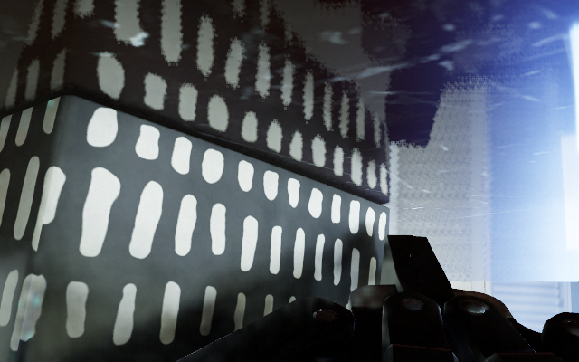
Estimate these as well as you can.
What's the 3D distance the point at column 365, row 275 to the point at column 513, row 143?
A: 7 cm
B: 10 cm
A

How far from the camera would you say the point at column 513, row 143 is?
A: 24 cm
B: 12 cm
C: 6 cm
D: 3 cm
B

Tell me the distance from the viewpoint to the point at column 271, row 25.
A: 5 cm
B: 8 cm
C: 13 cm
B

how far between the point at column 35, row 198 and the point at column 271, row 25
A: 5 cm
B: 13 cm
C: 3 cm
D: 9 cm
A

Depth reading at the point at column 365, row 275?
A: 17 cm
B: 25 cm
A

